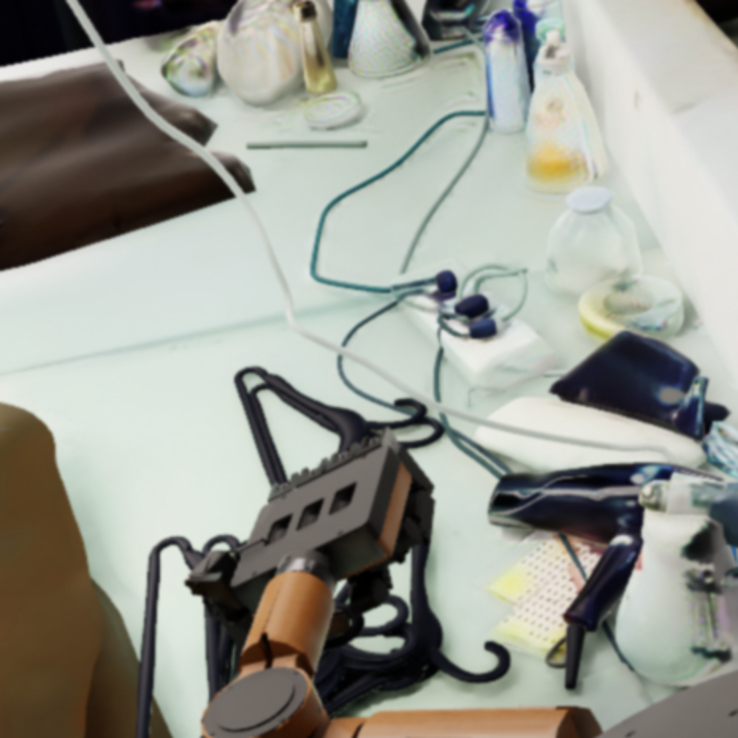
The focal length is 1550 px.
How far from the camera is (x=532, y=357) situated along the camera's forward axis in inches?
69.12

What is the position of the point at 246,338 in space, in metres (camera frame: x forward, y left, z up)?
(1.951, 0.155, 0.039)

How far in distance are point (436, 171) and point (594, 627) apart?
1009 mm

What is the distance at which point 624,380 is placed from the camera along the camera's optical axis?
1.68 meters

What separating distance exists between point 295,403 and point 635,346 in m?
0.39

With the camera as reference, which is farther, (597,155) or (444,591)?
(597,155)

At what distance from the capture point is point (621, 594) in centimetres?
141.8

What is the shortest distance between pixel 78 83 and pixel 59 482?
122.4cm

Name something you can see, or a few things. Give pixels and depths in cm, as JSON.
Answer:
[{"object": "black hanger", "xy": [352, 423], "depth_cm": 173.7}]

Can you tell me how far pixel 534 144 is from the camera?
2123 millimetres

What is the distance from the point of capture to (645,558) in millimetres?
1333

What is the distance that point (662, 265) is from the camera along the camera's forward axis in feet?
6.35

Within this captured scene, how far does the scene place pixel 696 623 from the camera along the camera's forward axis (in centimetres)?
131.8

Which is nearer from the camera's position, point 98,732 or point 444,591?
point 98,732

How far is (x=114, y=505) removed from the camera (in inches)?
66.71

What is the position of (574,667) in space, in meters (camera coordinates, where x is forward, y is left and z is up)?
(1.358, -0.180, -0.262)

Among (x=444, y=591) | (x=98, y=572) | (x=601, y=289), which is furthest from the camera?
(x=601, y=289)

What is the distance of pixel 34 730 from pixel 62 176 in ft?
3.98
